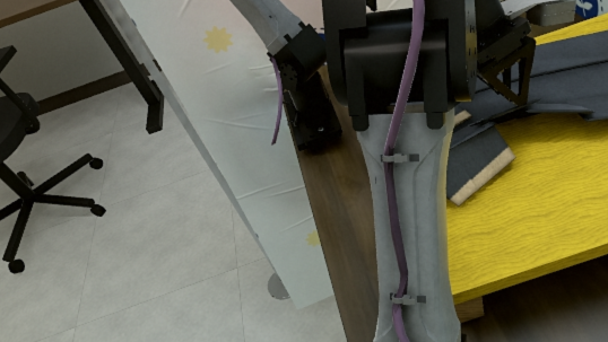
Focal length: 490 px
The range from the camera to the spot at pixel (481,22) is 20.4 inches.
From where the picture was taken, the spot at pixel (394,87) is about 12.5 inches away.
The distance between the lens and the spot at pixel (566,175) is 21.4 inches.
The spot at pixel (380,104) lies at roughly 13.9 inches from the camera.
The segment joining the spot at pixel (481,22) and the spot at pixel (484,301) has a length of 12.8 inches.
The camera is separated from the spot at pixel (484,301) by 22.5 inches.
